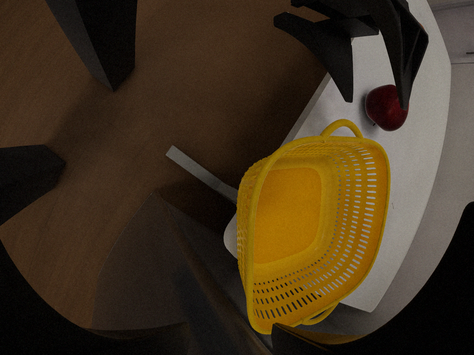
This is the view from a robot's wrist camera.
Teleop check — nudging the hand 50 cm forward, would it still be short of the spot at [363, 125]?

Nope.

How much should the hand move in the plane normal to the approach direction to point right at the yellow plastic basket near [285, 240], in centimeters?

The alignment correction needed for the yellow plastic basket near [285, 240] in the tool frame is 6.6 cm right and 3.5 cm down.

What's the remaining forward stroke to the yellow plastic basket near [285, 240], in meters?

The yellow plastic basket near [285, 240] is 0.171 m ahead.

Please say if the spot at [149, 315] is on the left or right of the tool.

Going by the photo, left.

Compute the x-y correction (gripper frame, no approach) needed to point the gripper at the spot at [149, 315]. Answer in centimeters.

The alignment correction needed for the spot at [149, 315] in the gripper frame is 14.8 cm left and 19.9 cm down.

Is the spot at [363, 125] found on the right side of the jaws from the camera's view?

Yep.

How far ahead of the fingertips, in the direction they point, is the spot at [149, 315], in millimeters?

179 mm in the pointing direction.

